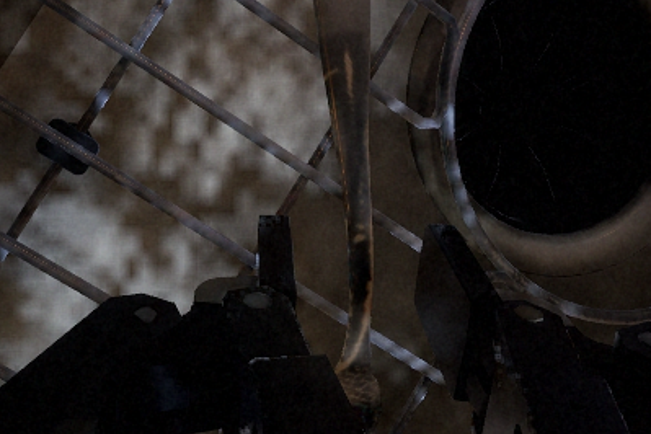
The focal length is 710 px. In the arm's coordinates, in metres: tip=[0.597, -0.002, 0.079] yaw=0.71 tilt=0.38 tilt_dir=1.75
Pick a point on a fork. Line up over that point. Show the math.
Fork: at (333, 13)
Spot straight below the gripper: (291, 231)
Gap right in the picture ≈ -0.005 m, after correcting for the viewing angle (in raw pixels, the point is right of the landing spot)
Gap up in the picture ≈ 0.058 m
Picture right, in the arm's axes = (cos(yaw), sin(yaw)) = (cos(0.71), sin(0.71)) = (0.758, 0.652)
Picture up, in the arm's axes = (-sin(yaw), cos(yaw)) = (-0.652, 0.758)
Move = gap right · picture right + gap up · picture up = -0.005 · (0.758, 0.652) + 0.058 · (-0.652, 0.758) = (-0.042, 0.041) m
Goal = tip + move = (0.597, -0.002) + (-0.042, 0.041) = (0.555, 0.039) m
Distance to move = √((-0.042)² + 0.041²) = 0.059 m
Lined up before the move (within 0.02 m)? 0.059 ≥ 0.02, so no
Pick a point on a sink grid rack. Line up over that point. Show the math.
Sink grid rack: at (74, 152)
Spot straight below the gripper: (291, 231)
Gap right in the picture ≈ -0.065 m
Gap up in the picture ≈ 0.022 m
Picture right, in the arm's axes = (cos(yaw), sin(yaw)) = (cos(0.71), sin(0.71)) = (0.758, 0.652)
Picture up, in the arm's axes = (-sin(yaw), cos(yaw)) = (-0.652, 0.758)
Move = gap right · picture right + gap up · picture up = -0.065 · (0.758, 0.652) + 0.022 · (-0.652, 0.758) = (-0.064, -0.026) m
Goal = tip + move = (0.597, -0.002) + (-0.064, -0.026) = (0.533, -0.028) m
Distance to move = √((-0.064)² + (-0.026)²) = 0.069 m
Lined up before the move (within 0.02 m)? 0.069 ≥ 0.02, so no
